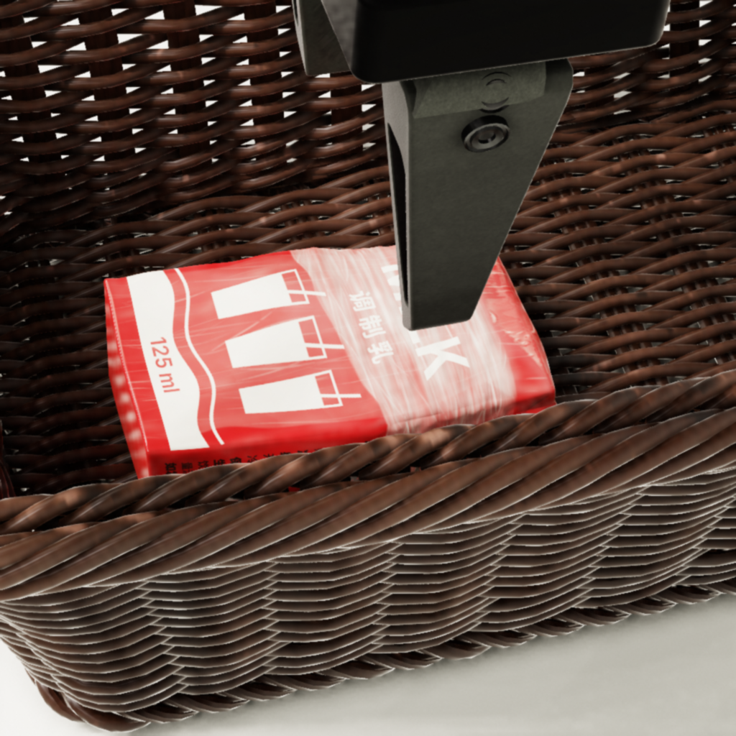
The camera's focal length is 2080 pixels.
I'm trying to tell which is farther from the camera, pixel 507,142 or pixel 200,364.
pixel 200,364
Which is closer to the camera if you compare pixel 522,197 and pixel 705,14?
pixel 522,197
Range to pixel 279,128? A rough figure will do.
around 0.49 m
